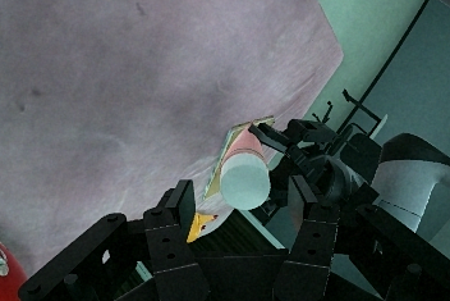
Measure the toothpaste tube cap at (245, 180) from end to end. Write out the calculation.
True size ≈ 3.7 cm
Edges: (245, 152), (245, 209)
Size in the image = 209 − 152 = 57 px
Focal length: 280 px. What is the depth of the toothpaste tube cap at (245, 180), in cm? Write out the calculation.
Depth = focal length × true size ÷ size in the image = 280 × 3.7 ÷ 57 = 18.2 cm
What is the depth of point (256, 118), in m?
0.581
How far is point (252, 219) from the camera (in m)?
1.097
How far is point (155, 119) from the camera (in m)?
0.361
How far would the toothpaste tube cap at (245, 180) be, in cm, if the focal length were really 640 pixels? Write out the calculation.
Depth = focal length × true size ÷ size in the image = 640 × 3.7 ÷ 57 = 41.5 cm
